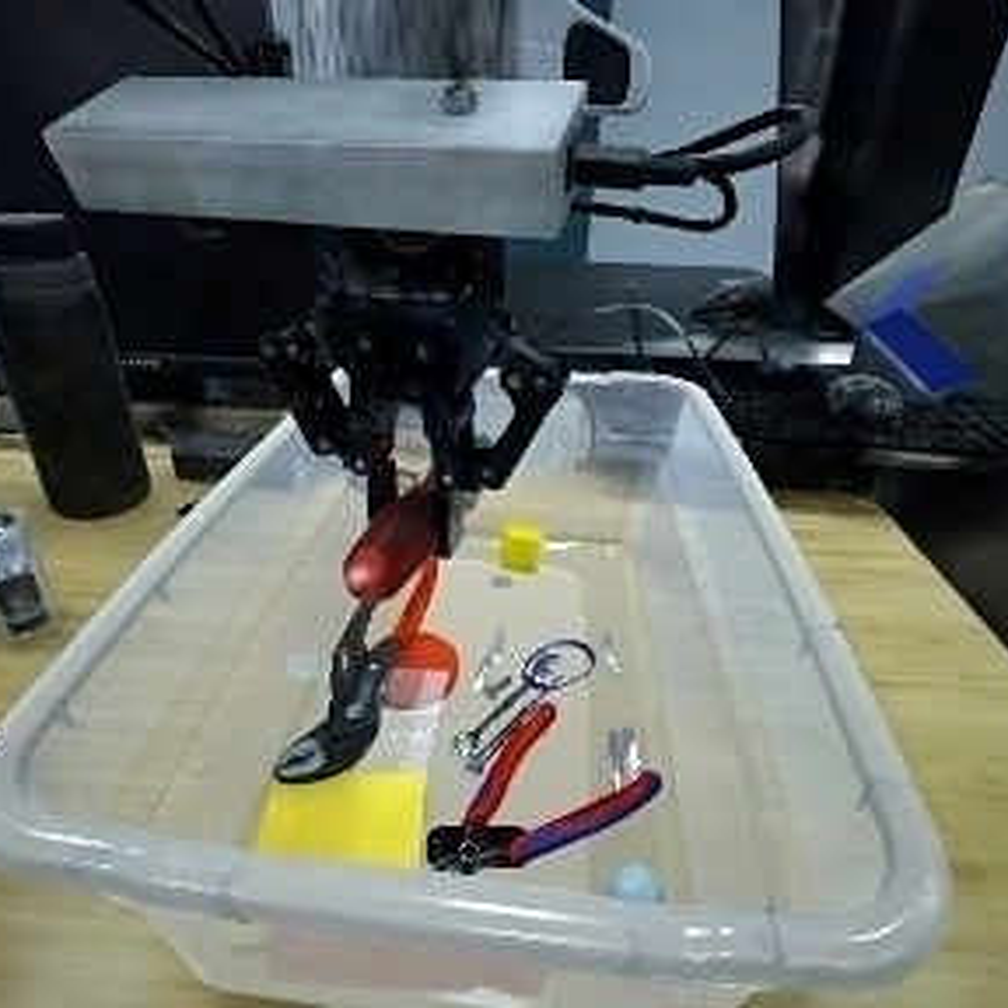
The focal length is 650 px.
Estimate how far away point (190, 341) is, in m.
0.651
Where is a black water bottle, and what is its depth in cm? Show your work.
Position in the image: (82, 428)
Edge pixels: (1, 266), (70, 521)
Apparent size = sqrt((70 - 1)**2 + (521 - 266)**2) = 264 px
Real size ~ 20.2 cm
Depth = focal length * real size / apparent size = 650 * 20.2 / 264 = 49.7 cm
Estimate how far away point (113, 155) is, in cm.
16.3
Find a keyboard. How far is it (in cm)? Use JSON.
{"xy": [974, 449], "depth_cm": 56.4}
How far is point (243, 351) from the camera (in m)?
0.650
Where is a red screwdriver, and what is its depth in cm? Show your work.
Position in the image: (407, 547)
Edge pixels: (378, 517), (429, 559)
Apparent size = sqrt((429 - 378)**2 + (559 - 517)**2) = 66 px
Real size ~ 3.0 cm
Depth = focal length * real size / apparent size = 650 * 3.0 / 66 = 29.5 cm
